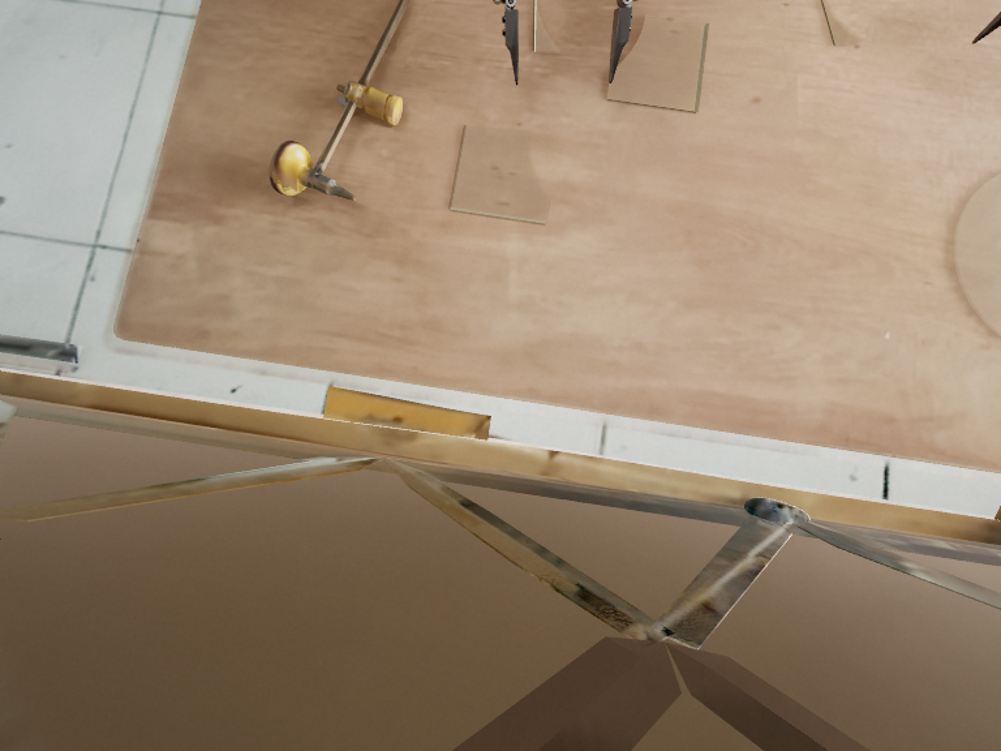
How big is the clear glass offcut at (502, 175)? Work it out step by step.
True size ≈ 11.0 cm
Edge pixels: (496, 218), (510, 126)
Apparent size = sqrt((510 - 496)^2 + (218 - 126)^2) = 93 px
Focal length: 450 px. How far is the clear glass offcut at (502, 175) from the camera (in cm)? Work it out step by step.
Distance = focal length * true size / apparent size = 450 * 11.0 / 93 = 53.2 cm
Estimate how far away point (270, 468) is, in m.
0.306
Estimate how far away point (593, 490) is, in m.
0.350
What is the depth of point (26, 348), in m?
0.490
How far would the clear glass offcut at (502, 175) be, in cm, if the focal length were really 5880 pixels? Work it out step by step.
Distance = focal length * true size / apparent size = 5880 * 11.0 / 93 = 695.5 cm
